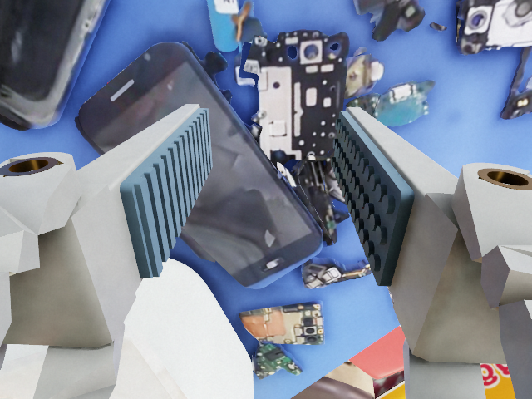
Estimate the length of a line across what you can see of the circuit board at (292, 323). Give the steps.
Real span ≈ 5.8 cm
Edges: (244, 327), (324, 322)
Span in pixels = sqrt((324 - 244)^2 + (327 - 322)^2) = 80 px
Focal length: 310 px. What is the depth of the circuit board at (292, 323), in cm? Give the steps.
Depth = focal length * real span / span in pixels = 310 * 5.8 / 80 = 22.5 cm
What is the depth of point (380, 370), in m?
0.744
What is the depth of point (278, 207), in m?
0.177
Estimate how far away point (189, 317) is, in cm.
17.3
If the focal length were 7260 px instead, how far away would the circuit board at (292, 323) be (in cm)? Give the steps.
Depth = focal length * real span / span in pixels = 7260 * 5.8 / 80 = 526.4 cm
